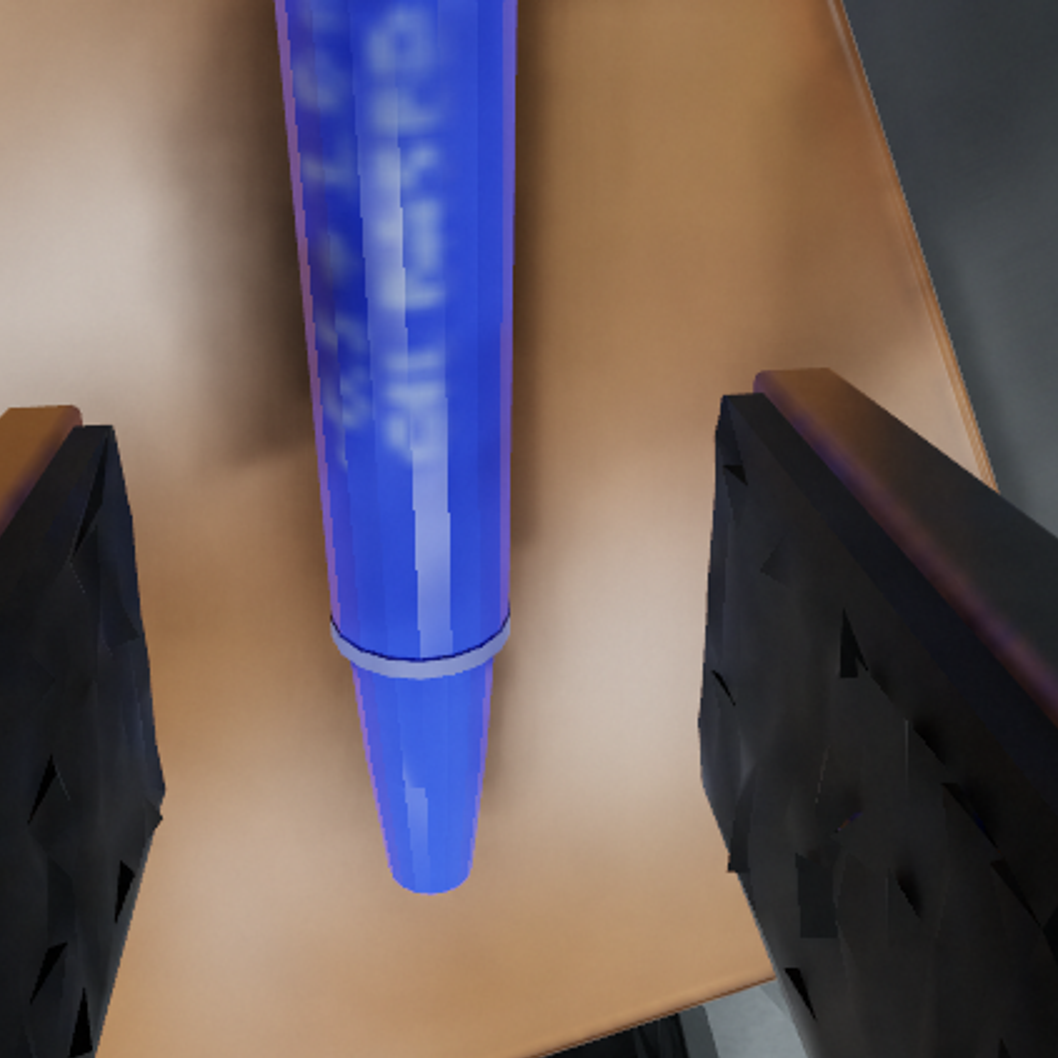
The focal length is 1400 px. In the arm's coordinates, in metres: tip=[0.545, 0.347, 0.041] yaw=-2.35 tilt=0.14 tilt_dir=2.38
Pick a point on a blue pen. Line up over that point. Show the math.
Blue pen: pixel (371, 206)
Where the gripper would land: (416, 515)
Error right in the picture ≈ -0.001 m
Error up in the picture ≈ 0.020 m
Picture right, in the arm's axes = (cos(yaw), sin(yaw)) = (cos(-2.35), sin(-2.35)) = (-0.703, -0.711)
Picture up, in the arm's axes = (-sin(yaw), cos(yaw)) = (0.711, -0.703)
Move = error right × picture right + error up × picture up = -0.001 × (-0.703, -0.711) + 0.020 × (0.711, -0.703) = (0.015, -0.013) m
Target = tip + move = (0.545, 0.347) + (0.015, -0.013) = (0.560, 0.334) m
Distance to move = √(0.015² + (-0.013)²) = 0.01985 m
Lined up to begin with (within 0.02 m)? 0.01985 < 0.02, so yes
